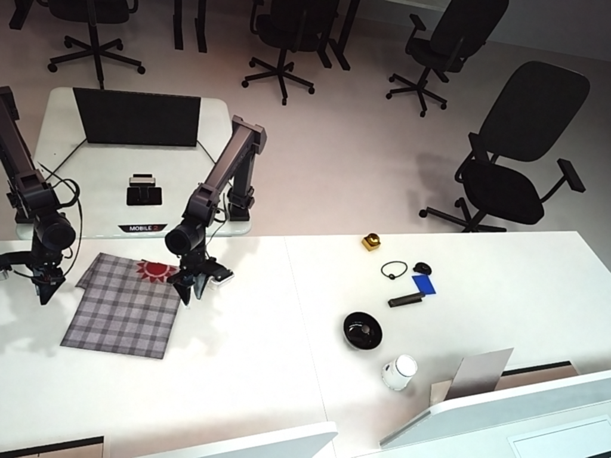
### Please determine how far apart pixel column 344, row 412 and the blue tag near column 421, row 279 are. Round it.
A string stretched from pixel column 344, row 412 to the blue tag near column 421, row 279 would measure 2 ft.

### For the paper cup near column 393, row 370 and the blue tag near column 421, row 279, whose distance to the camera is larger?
In this photo, of the paper cup near column 393, row 370 and the blue tag near column 421, row 279, the more distant one is the blue tag.

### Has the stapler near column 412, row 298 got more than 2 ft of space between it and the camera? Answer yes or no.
yes

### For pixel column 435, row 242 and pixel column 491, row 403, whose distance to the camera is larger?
From the camera's viewpoint, the farther of pixel column 435, row 242 and pixel column 491, row 403 is pixel column 435, row 242.

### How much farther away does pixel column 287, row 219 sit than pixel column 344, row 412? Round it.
Along the optical axis, pixel column 287, row 219 is offset behind pixel column 344, row 412 by 5 ft.

